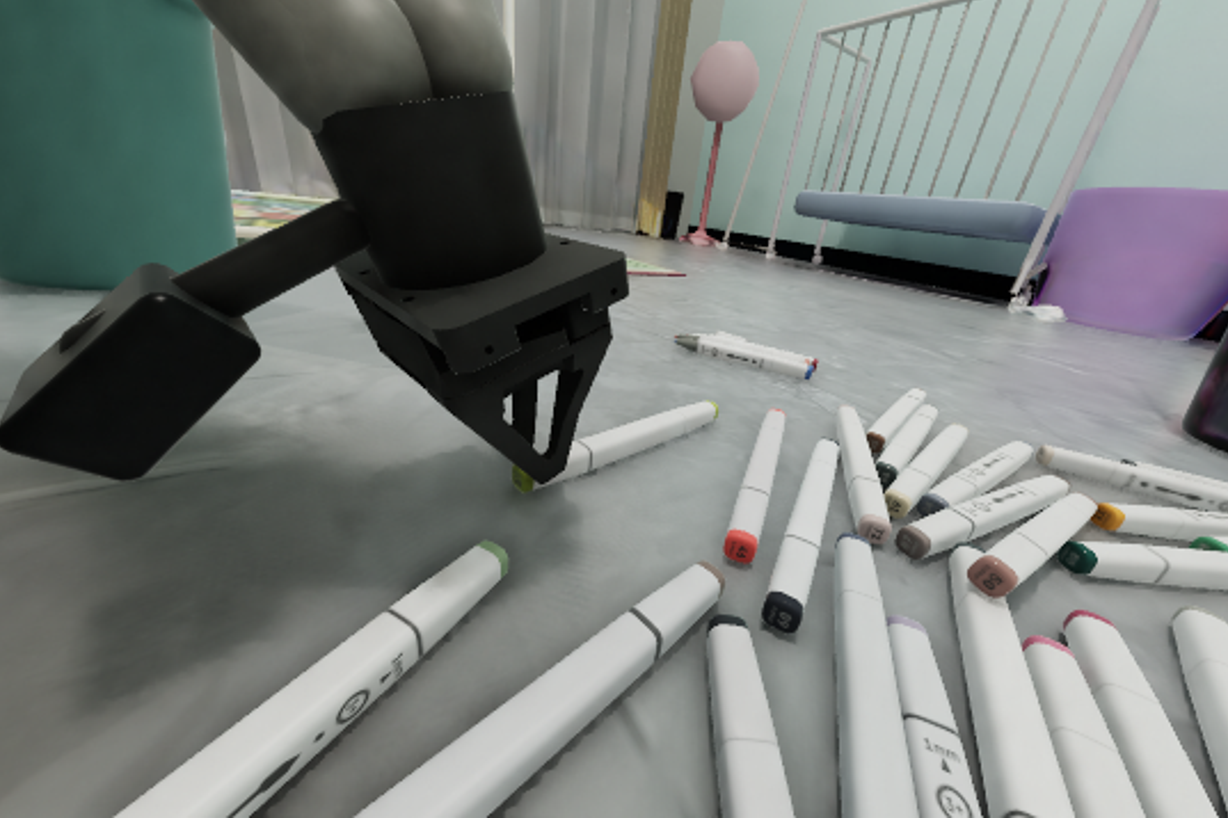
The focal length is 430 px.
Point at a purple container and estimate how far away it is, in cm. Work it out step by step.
Position in the image: (1176, 268)
Endpoints: (1150, 337), (1169, 187)
Size in the image = sqrt((1169 - 1150)^2 + (337 - 187)^2) = 151 px
True size: about 33.9 cm
Distance = focal length * true size / size in the image = 430 * 33.9 / 151 = 96.5 cm
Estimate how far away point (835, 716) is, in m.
0.13
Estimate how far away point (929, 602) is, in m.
0.18
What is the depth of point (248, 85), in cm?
138.3
